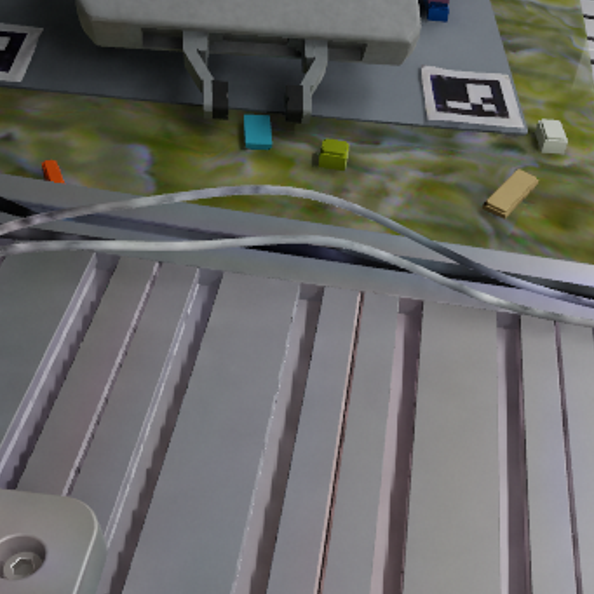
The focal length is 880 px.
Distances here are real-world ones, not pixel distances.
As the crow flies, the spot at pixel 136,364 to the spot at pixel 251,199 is 21 centimeters.
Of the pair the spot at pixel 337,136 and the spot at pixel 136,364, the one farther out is the spot at pixel 337,136.
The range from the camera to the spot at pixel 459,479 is 29 centimeters.
